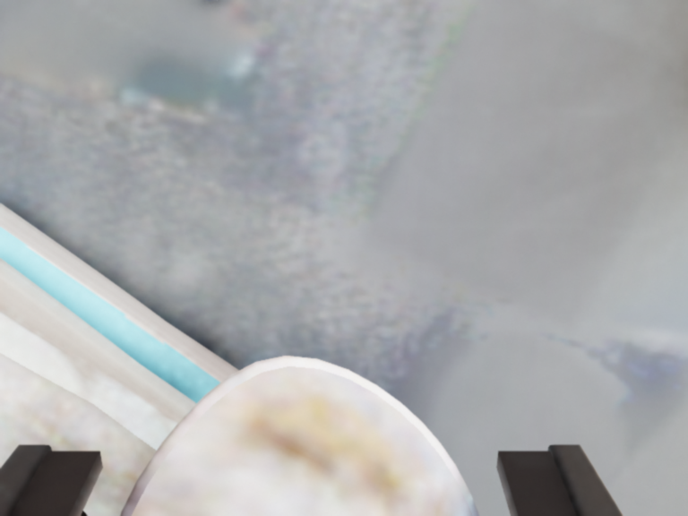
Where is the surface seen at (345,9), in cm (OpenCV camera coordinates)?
(0.0, -7.5, 21.1)

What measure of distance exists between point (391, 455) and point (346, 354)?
11.4 centimetres

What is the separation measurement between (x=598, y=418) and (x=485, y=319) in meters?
0.049

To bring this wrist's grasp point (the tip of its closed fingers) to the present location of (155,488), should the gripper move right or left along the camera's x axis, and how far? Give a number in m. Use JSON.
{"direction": "left", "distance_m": 0.022}

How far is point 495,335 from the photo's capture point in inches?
8.73

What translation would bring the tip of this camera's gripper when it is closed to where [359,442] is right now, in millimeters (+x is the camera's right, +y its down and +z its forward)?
(9, -7, -3)

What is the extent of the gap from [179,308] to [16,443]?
8.1 cm

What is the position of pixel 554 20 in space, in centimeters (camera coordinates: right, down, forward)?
(6.4, -7.2, 21.2)

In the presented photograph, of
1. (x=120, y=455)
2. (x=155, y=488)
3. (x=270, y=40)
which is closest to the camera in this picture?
(x=155, y=488)

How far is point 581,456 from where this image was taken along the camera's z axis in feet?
0.325

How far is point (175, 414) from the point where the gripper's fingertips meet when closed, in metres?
0.081

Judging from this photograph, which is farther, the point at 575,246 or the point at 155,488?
the point at 575,246

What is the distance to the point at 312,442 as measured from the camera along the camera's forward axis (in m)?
0.108

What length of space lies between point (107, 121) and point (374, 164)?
3.25 inches

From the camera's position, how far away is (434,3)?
0.211m

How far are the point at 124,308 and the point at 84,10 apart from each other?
91 mm

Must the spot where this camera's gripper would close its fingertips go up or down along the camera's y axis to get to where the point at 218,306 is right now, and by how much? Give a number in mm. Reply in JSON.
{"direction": "up", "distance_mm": 20}

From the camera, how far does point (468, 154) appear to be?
0.216 metres

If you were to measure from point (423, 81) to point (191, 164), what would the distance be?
0.247 ft

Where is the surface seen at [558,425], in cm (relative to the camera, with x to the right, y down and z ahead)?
(6.9, 5.4, 22.5)

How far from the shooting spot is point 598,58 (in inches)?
8.38

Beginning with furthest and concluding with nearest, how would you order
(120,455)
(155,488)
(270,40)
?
(270,40) → (120,455) → (155,488)

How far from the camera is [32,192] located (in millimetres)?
216

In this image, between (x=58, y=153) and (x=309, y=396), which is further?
(x=58, y=153)

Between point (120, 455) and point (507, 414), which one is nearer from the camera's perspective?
point (120, 455)

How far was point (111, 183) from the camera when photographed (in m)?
0.216

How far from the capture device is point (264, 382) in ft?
0.350
